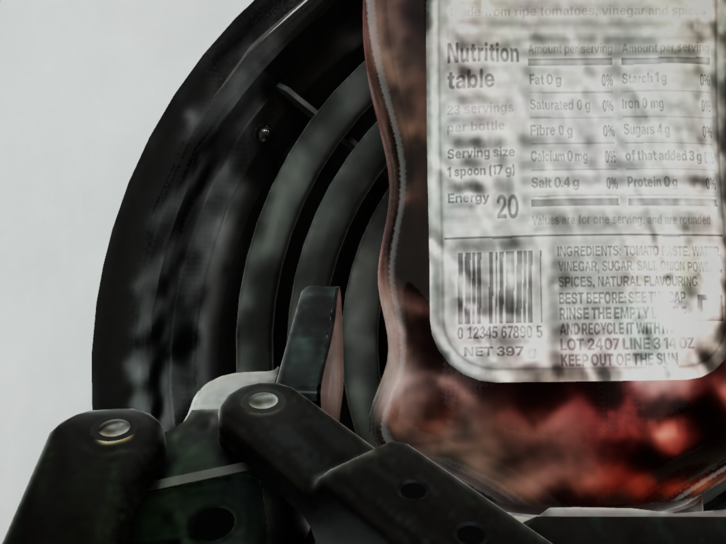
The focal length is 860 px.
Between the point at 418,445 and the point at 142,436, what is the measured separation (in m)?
0.06

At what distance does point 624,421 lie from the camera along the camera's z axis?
0.487 feet

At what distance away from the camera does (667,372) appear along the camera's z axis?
15.0 centimetres

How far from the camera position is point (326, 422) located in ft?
0.36

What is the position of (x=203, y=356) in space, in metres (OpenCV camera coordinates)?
(-0.041, 0.022, 0.220)

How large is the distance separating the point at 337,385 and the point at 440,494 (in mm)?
60

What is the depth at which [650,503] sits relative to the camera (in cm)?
14.9

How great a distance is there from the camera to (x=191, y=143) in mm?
207

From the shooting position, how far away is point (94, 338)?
20.8cm

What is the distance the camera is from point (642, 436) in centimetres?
14.8

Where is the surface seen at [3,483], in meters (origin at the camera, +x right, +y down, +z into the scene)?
(-0.086, 0.051, 0.207)

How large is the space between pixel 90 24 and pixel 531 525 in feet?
0.57

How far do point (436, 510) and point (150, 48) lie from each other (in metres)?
0.16

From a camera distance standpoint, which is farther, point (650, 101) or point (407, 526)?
point (650, 101)

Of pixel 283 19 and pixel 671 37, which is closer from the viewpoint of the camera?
pixel 671 37

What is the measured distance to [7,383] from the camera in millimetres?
209

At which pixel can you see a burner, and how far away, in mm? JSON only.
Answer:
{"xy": [259, 264], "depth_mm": 203}

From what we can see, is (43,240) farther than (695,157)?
Yes
